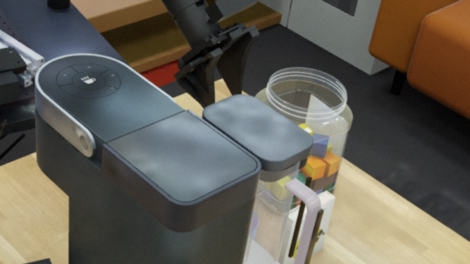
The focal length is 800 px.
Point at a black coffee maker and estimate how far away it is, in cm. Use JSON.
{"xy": [138, 151], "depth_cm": 81.1}
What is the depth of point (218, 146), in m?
0.832
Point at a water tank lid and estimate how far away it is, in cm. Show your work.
Position in the image: (289, 148)
Edge pixels: (213, 103), (305, 164)
Apparent span = sqrt((305 - 213)^2 + (164 - 103)^2) = 110 px
True span ≈ 12.5 cm
Distance from the camera = focal length * true span / apparent span = 800 * 12.5 / 110 = 90.9 cm
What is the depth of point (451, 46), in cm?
251.4
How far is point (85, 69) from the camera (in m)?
0.924
